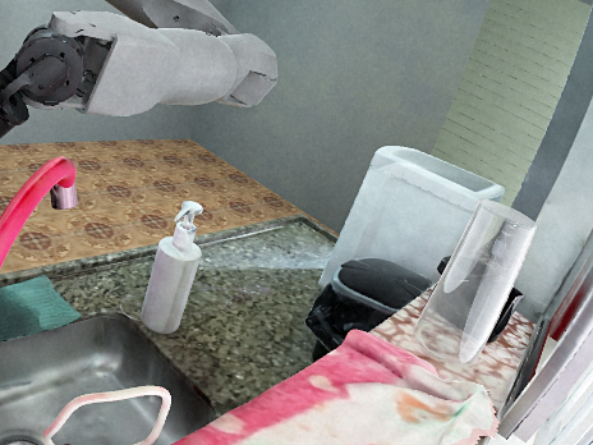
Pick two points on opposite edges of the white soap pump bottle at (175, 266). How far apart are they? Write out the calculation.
True span ≈ 7.0 cm
Opposite edges: (154, 260), (195, 273)
Span in pixels = √((195 − 154)² + (273 − 260)²) = 43 px
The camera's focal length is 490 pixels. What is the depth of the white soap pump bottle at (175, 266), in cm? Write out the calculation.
Depth = focal length × true span ÷ span in pixels = 490 × 7.0 ÷ 43 = 79.8 cm
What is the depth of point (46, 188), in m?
0.361
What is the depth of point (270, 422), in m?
0.356
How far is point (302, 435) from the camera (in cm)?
34.9
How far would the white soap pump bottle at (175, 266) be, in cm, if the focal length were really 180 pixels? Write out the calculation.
Depth = focal length × true span ÷ span in pixels = 180 × 7.0 ÷ 43 = 29.3 cm
